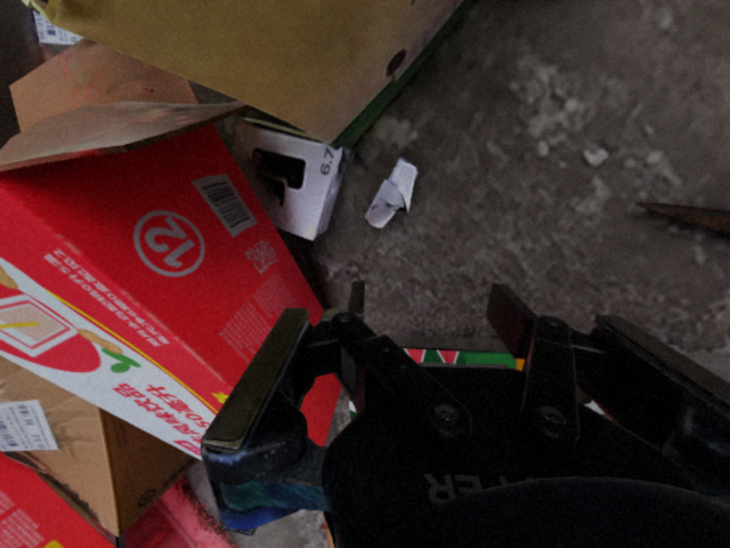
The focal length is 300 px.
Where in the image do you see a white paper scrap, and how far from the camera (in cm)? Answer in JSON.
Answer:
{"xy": [405, 176], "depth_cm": 29.7}

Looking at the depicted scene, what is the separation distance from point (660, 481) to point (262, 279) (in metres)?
0.273

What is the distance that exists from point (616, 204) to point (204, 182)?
1.232 ft

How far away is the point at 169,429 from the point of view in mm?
314

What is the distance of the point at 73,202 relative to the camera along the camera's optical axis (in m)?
0.164

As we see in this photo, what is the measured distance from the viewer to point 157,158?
208 mm

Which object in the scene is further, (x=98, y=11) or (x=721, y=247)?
(x=721, y=247)

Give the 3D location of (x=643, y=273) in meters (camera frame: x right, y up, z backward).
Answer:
(0.274, 0.001, -0.293)

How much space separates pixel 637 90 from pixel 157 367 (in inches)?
18.53

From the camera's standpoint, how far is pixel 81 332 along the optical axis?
21.3cm

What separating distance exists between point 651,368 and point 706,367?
0.319 metres

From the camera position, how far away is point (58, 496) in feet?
1.244

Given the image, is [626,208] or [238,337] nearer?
[238,337]

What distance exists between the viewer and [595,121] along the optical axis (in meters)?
0.281

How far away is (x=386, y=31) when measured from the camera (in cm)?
19.5

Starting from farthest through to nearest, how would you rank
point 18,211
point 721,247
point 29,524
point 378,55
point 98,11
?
point 29,524 → point 721,247 → point 378,55 → point 18,211 → point 98,11

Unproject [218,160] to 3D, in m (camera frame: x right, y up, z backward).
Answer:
(-0.123, 0.095, -0.249)

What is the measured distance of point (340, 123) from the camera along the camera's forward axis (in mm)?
263
